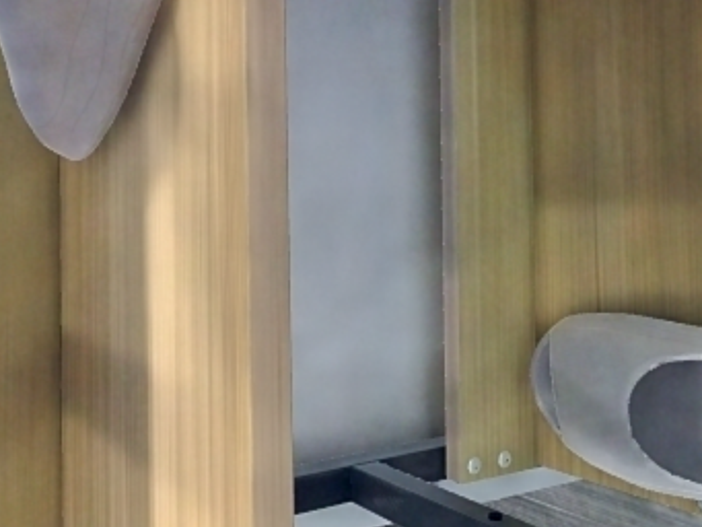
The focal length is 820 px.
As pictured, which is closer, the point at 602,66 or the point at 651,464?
the point at 651,464

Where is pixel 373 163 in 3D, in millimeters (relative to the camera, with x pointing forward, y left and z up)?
(636, -17, 78)

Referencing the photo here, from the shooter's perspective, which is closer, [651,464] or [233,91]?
[233,91]

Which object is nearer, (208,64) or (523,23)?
(208,64)

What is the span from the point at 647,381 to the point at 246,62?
1.344 ft

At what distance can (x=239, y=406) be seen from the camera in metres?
0.264

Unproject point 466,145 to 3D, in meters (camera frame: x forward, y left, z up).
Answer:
(0.617, -0.086, 0.089)

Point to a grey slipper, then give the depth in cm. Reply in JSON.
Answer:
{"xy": [633, 412], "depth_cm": 57.6}

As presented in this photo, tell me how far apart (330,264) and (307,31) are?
17.4 centimetres

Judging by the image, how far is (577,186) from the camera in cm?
62.1

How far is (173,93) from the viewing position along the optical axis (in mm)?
303

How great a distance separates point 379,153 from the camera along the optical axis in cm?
63.9

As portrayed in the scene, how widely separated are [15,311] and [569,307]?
15.62 inches

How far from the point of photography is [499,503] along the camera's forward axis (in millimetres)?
1147

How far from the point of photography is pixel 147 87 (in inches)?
12.85

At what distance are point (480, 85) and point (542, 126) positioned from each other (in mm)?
61

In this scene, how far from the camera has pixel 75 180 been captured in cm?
41.9

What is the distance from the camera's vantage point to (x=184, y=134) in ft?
0.969
